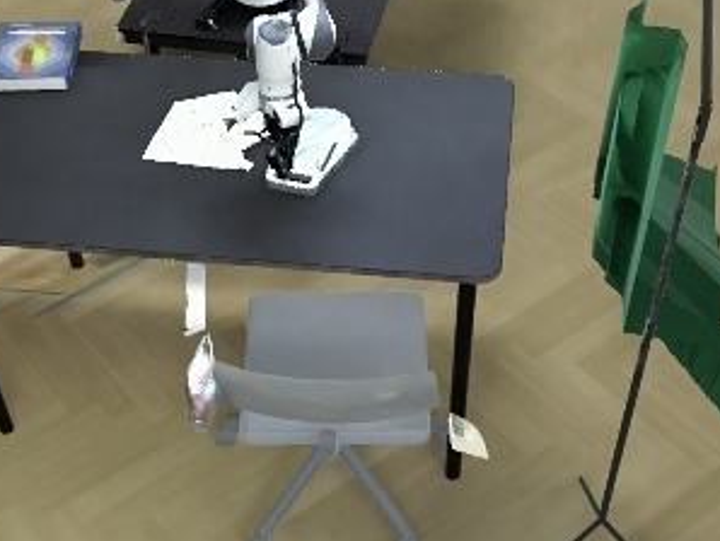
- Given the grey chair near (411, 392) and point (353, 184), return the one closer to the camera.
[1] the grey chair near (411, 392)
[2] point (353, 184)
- 1
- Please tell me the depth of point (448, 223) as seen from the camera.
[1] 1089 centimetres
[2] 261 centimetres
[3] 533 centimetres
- 2
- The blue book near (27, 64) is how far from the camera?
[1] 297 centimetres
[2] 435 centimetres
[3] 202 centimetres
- 1
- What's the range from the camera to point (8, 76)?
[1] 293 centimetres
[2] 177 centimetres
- 1
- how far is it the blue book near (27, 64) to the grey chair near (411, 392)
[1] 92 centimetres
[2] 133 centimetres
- 2
